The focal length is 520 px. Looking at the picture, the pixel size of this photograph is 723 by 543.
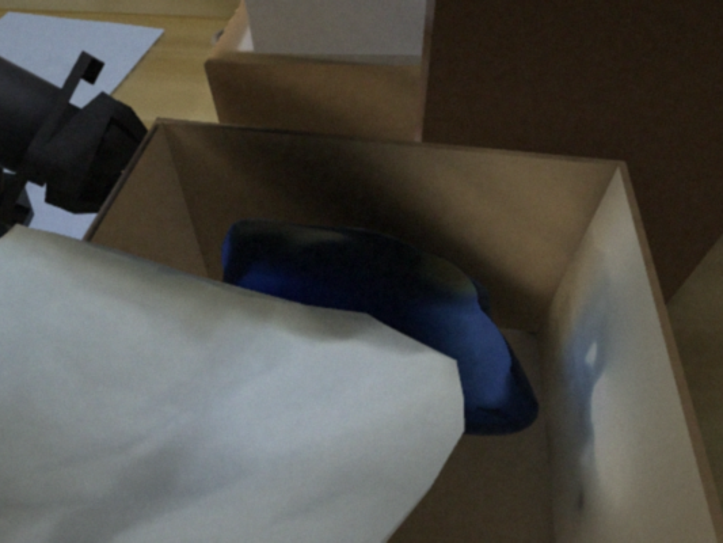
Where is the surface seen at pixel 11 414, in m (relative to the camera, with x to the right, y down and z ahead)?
(-0.107, 0.044, 0.165)

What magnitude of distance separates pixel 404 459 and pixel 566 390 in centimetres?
16.3

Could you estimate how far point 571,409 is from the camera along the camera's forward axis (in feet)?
0.937

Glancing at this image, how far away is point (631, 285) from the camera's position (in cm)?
22.4

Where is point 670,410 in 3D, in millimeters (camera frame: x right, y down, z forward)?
(111, 50, 182)

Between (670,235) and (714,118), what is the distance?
0.298 ft

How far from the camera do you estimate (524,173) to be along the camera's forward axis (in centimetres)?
26.4

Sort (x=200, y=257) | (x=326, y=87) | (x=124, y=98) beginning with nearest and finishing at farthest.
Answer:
(x=326, y=87)
(x=200, y=257)
(x=124, y=98)

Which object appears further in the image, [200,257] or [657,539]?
[200,257]

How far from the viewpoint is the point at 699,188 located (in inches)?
11.60

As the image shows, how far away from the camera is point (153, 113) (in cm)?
54.8

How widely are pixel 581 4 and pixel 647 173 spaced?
0.114 meters

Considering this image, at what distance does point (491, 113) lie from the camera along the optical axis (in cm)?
26.3

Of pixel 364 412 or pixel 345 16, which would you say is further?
pixel 345 16

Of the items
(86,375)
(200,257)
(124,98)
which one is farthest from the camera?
(124,98)

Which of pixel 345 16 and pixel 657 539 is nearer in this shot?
pixel 657 539

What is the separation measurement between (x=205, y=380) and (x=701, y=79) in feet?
0.854

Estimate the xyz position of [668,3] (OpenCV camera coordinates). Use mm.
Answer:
(131, -114, 215)

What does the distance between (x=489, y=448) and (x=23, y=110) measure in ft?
1.084

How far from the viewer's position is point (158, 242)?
28.8cm

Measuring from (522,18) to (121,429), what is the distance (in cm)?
22.5

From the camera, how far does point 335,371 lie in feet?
0.633

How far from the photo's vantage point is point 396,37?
1.027 feet
